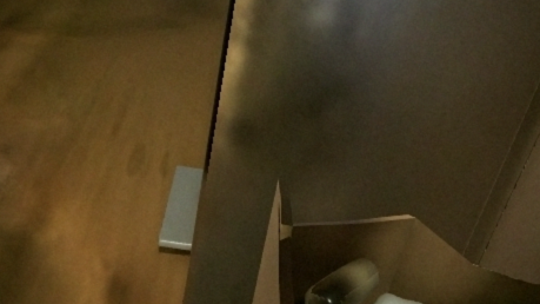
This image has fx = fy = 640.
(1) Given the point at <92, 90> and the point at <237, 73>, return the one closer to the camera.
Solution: The point at <237, 73>
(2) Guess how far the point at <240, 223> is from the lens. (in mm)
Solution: Around 571mm
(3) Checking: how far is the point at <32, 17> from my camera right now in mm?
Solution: Around 1356mm
